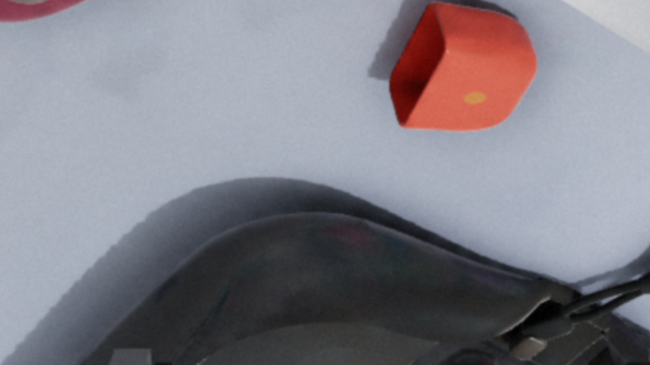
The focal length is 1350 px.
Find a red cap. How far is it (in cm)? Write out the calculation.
Pixel: (482, 77)
Endpoints: (397, 60), (531, 83)
Size in the image = sqrt((531 - 397)^2 + (83 - 60)^2) = 136 px
Actual size ≈ 3.0 cm
Depth = focal length * actual size / size in the image = 1350 * 3.0 / 136 = 29.8 cm
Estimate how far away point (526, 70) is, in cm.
28.6
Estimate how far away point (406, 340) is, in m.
0.362
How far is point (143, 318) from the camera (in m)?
0.329
